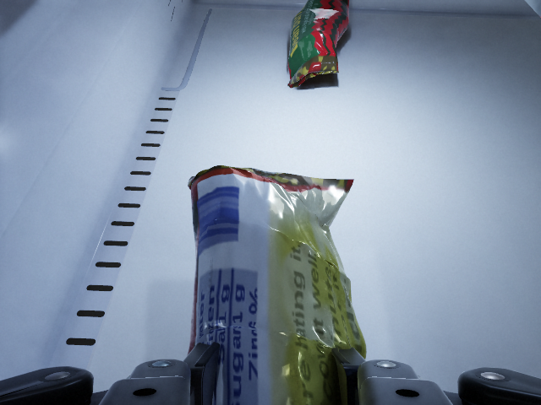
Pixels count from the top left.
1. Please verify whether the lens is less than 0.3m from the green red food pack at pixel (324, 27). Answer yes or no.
no
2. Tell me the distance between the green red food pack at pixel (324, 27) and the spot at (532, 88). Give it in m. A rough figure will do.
0.22m
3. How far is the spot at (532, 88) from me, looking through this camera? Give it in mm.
383mm
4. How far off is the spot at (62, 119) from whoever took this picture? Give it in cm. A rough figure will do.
22cm
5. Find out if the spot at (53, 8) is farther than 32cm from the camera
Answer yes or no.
no
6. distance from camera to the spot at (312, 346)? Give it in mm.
101mm
